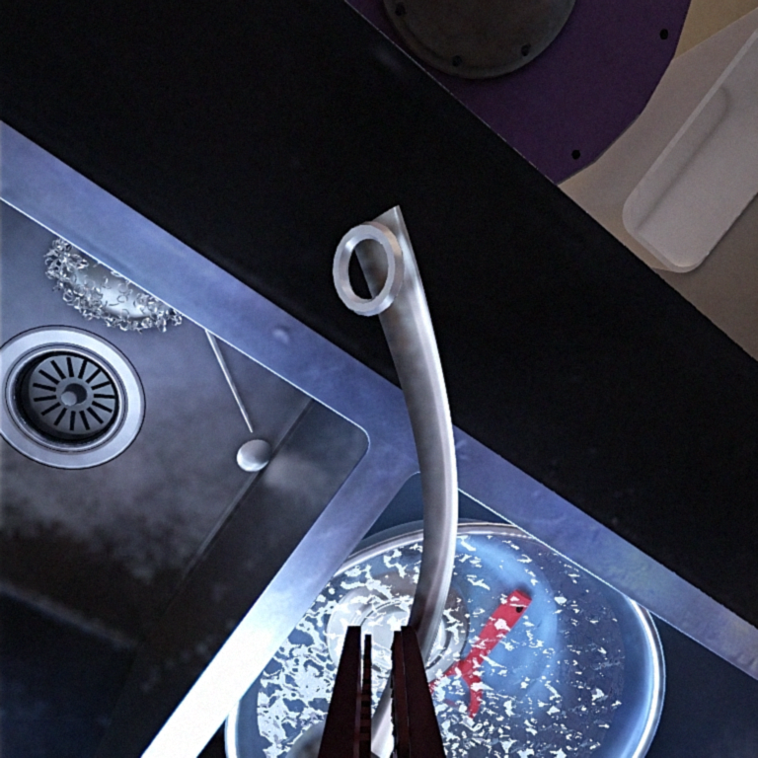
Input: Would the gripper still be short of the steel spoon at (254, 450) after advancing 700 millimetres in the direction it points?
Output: no
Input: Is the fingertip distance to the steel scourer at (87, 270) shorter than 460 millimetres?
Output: yes
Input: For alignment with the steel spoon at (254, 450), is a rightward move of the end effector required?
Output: no
